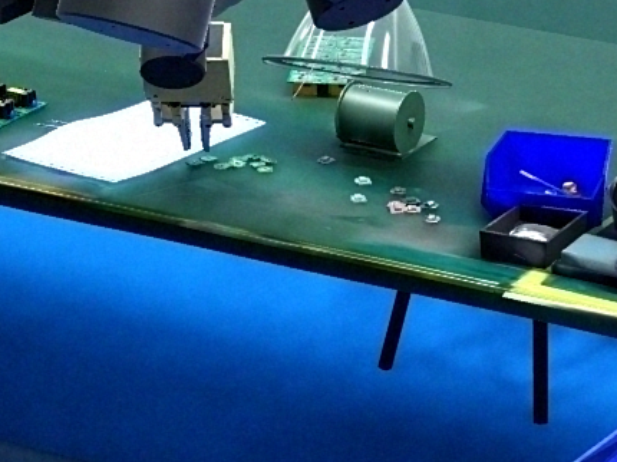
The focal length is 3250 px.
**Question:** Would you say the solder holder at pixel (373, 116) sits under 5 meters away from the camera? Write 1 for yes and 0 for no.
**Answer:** 1

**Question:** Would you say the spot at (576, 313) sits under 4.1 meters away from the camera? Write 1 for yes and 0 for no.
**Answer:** 1

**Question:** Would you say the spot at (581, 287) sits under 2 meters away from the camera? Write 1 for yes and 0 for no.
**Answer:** 0

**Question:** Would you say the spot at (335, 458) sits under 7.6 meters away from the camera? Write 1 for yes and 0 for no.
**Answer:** 1

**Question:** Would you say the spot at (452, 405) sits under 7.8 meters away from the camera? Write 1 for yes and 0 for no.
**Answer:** 1

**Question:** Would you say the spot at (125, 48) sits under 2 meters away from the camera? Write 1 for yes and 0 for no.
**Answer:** 0

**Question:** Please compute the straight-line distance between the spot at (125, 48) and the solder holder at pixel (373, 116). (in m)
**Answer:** Looks like 0.43 meters.

